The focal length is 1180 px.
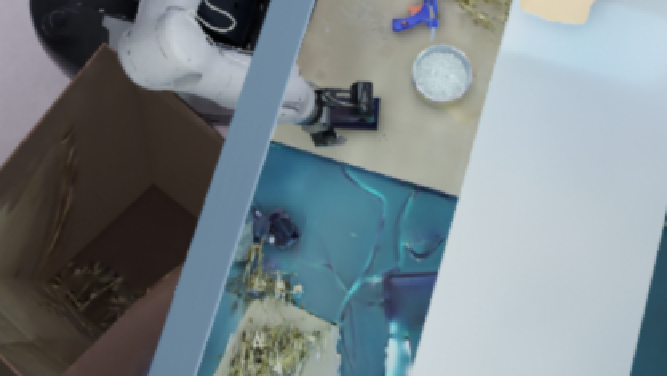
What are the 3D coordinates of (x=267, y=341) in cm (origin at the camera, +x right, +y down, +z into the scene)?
(-13.0, 30.5, 236.4)

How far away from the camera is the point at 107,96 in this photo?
272.6 cm

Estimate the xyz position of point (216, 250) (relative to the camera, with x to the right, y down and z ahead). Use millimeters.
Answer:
(-135, 72, 1379)

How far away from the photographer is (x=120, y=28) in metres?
2.938

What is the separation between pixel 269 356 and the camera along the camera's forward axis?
7.683 feet

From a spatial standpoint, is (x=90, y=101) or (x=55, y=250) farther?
(x=55, y=250)

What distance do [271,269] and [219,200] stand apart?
3.456 feet

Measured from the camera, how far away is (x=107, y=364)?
8.401ft

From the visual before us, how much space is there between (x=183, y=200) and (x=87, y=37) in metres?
0.510

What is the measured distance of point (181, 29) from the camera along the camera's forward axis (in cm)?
181.7

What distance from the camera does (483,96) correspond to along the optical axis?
250.5 centimetres

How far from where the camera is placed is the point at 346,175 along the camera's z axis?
2478mm

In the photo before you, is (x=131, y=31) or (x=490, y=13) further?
(x=490, y=13)

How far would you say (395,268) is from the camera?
2.432 metres

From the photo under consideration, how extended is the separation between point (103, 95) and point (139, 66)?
0.901m

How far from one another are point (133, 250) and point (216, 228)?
1.842 metres

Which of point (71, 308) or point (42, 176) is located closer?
point (42, 176)
